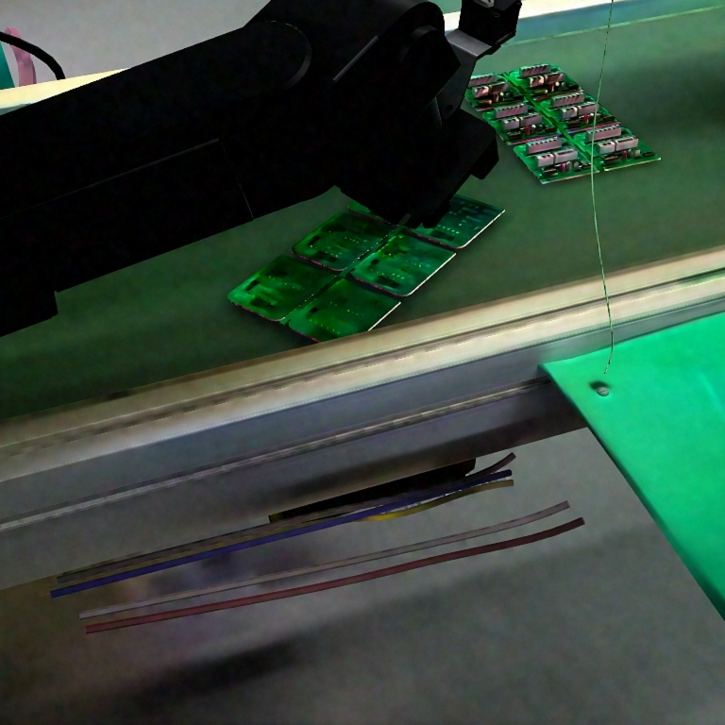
[INFO] d(the green circuit board panel at x=528, y=85, pixel x=413, y=401): 430 millimetres.
[INFO] pixel x=414, y=419 distance from viewpoint: 581 millimetres.
[INFO] far object the green circuit board panel at x=528, y=85 vs pixel x=265, y=22: The green circuit board panel at x=528, y=85.
[INFO] nearer the camera, pixel x=100, y=522 or pixel x=666, y=72: Pixel x=100, y=522.
